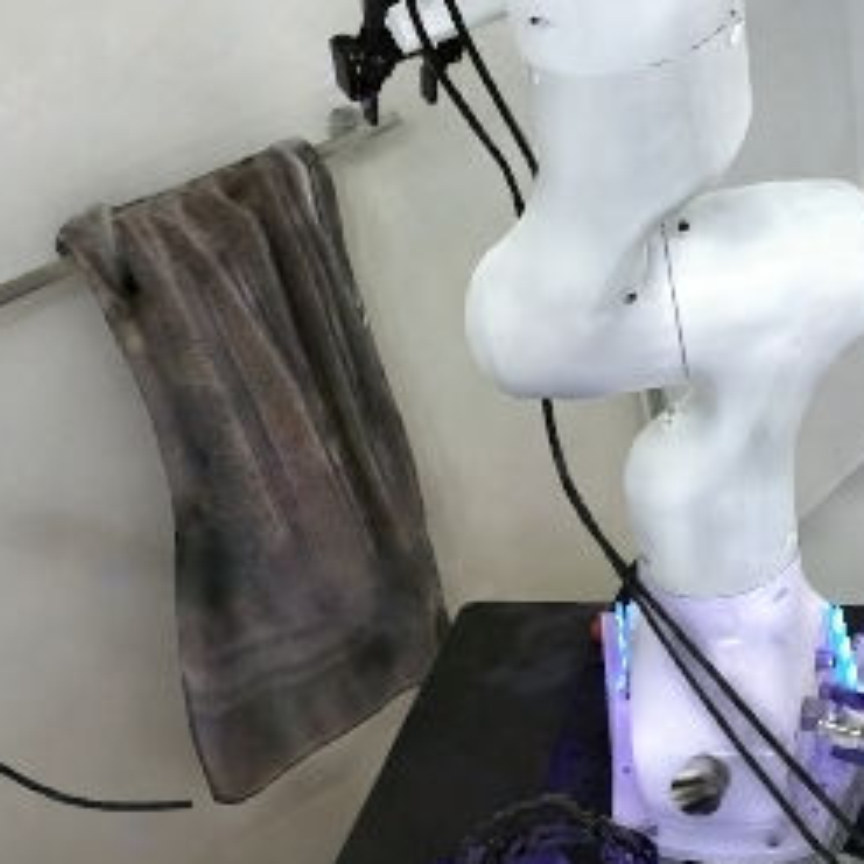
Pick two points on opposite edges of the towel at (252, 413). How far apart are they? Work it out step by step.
Physical size ≈ 70.2 cm
Endpoints: (188, 182), (342, 737)
Size in the image = √((342 - 188)² + (737 - 182)²) = 576 px
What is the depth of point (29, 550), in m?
1.25
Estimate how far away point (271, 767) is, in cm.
139.5
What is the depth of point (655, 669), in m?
0.77
